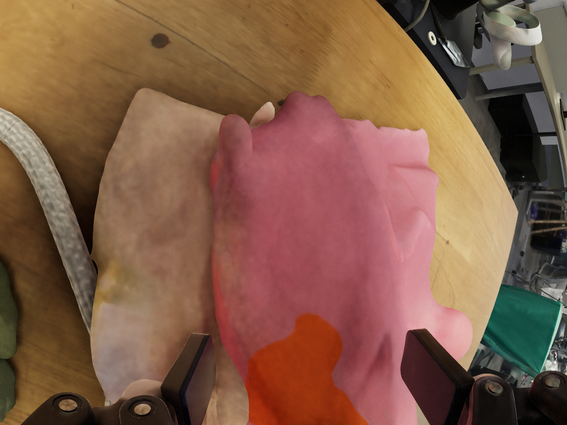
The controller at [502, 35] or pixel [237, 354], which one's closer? It's pixel [237, 354].
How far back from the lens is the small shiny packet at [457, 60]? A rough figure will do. 35 centimeters from the camera.
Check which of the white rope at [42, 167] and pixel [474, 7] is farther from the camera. Pixel [474, 7] is more distant.
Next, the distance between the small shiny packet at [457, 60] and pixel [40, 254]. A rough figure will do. That's roughly 52 centimeters.
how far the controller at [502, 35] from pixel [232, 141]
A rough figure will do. Just about 42 centimeters.
